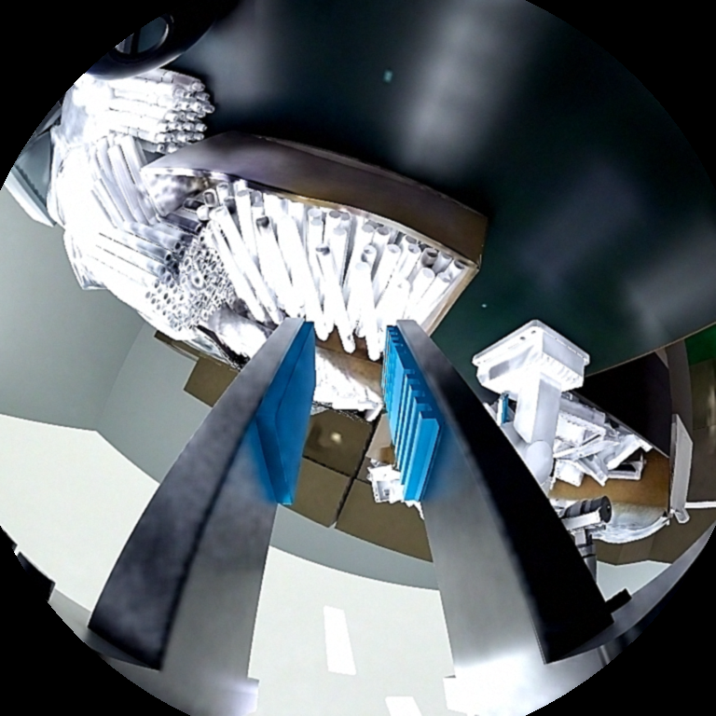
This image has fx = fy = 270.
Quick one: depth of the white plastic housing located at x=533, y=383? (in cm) 23.6 cm.
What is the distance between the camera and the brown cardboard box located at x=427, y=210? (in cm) 14.3 cm.
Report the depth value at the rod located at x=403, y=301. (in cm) 16.9 cm.
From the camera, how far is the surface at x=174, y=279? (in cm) 18.1 cm.
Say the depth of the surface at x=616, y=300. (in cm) 15.2 cm.
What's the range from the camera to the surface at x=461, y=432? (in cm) 3.3 cm.
